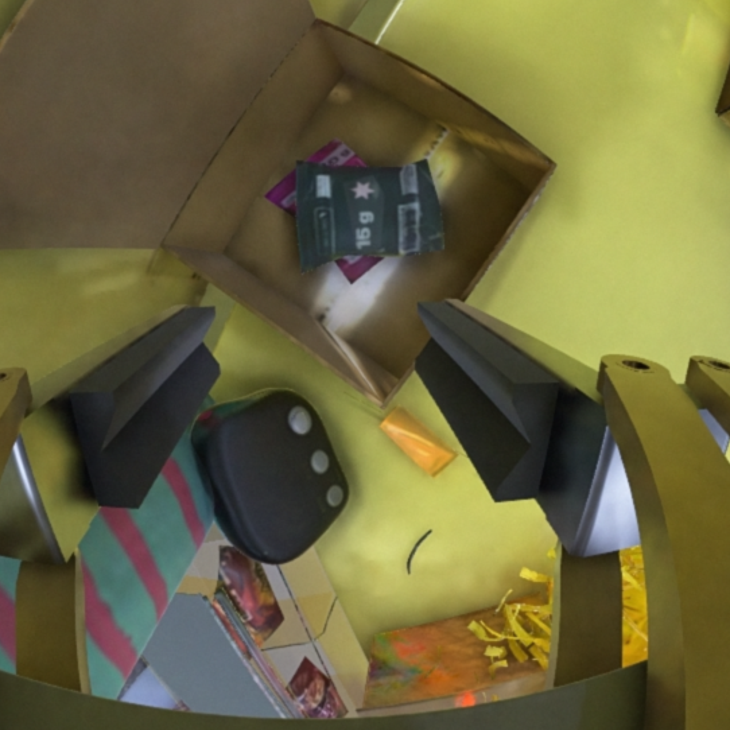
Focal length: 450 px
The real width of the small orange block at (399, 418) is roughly 0.016 m.
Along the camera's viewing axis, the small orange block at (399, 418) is 0.205 m out.
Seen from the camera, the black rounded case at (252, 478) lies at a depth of 0.182 m.
